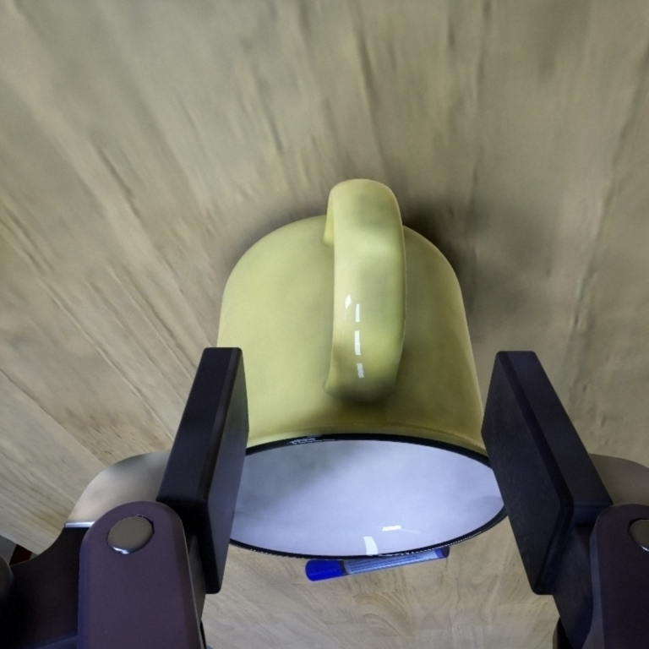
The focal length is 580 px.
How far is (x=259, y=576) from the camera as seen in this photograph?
1.783 feet

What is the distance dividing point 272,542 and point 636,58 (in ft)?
0.595

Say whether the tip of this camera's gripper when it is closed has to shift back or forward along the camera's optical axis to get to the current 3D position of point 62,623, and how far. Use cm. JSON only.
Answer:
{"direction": "back", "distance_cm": 4.9}

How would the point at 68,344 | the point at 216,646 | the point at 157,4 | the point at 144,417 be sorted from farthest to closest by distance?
the point at 216,646
the point at 144,417
the point at 68,344
the point at 157,4

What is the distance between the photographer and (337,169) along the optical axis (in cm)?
18.0

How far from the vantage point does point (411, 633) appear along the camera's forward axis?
0.762m

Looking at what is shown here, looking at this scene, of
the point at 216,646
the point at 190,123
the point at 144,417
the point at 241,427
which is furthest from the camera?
the point at 216,646

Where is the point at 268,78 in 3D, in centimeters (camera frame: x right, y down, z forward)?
(-1.5, -6.6, 15.6)

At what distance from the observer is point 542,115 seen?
0.165 meters

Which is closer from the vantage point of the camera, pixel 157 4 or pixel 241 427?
pixel 241 427

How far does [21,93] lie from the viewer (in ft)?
0.522

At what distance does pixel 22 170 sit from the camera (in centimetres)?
17.9

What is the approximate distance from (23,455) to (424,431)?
0.287 metres

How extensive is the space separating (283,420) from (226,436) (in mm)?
53

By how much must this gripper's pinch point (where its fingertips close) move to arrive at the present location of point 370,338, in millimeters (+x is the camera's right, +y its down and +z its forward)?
(2, -8, 10)

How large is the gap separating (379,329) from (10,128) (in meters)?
0.124

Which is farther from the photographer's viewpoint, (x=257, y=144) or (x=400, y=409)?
(x=257, y=144)

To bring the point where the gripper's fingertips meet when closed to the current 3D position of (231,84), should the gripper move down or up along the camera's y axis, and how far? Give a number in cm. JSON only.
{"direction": "up", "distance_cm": 7.5}

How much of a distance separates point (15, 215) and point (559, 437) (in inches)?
7.15

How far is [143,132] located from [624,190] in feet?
0.492

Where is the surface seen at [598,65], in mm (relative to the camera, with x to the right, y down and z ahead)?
(72, -68, 154)

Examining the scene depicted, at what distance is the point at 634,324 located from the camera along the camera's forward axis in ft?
0.796

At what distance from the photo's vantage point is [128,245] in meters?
0.205

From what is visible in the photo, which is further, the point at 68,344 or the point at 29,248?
the point at 68,344

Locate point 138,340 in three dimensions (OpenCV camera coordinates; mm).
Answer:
(-80, 7, 249)

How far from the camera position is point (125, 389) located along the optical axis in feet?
0.920

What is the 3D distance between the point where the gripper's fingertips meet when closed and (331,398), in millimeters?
29
